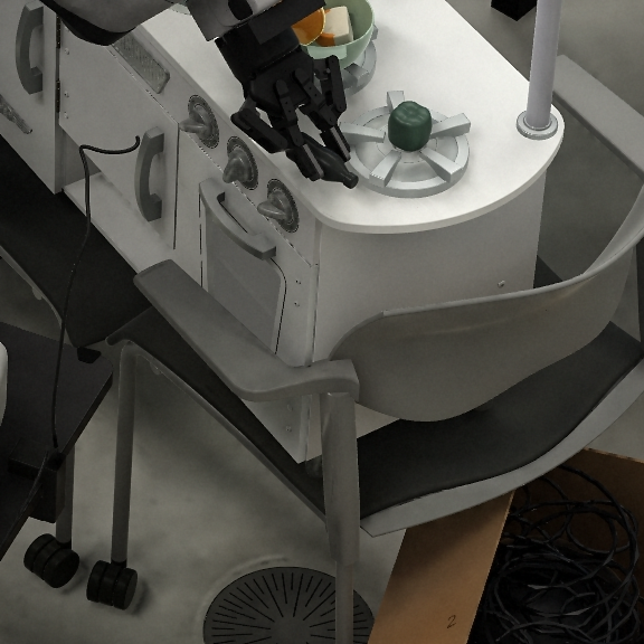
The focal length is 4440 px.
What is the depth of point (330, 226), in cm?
449.4
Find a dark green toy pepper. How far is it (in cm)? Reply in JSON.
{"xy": [404, 131], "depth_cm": 451.6}
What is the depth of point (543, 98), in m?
4.572
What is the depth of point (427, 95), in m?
4.634
